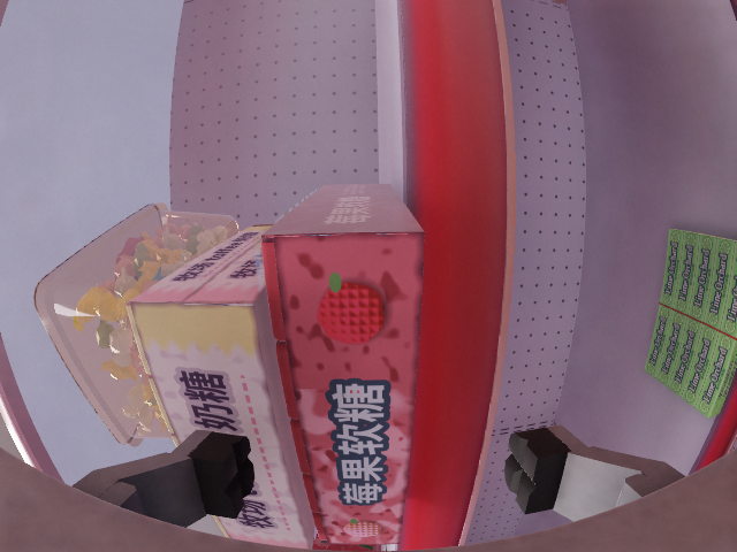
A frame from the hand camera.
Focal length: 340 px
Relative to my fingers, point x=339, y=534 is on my left.
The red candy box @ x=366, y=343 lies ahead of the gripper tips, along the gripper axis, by 0.006 m.
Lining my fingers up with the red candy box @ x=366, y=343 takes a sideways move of 0.004 m left.
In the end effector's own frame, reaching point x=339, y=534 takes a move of 0.017 m left, 0.069 m down and 0.041 m forward.
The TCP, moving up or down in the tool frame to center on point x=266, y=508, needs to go 0.039 m down.
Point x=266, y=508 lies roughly 0.060 m from the fingertips.
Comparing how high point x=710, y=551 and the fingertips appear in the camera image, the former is lower.
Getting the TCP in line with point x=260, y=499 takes 0.043 m left and 0.033 m down.
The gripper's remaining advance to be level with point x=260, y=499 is 0.019 m.
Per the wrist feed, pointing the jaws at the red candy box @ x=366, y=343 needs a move up.
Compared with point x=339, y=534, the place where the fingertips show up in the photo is higher.
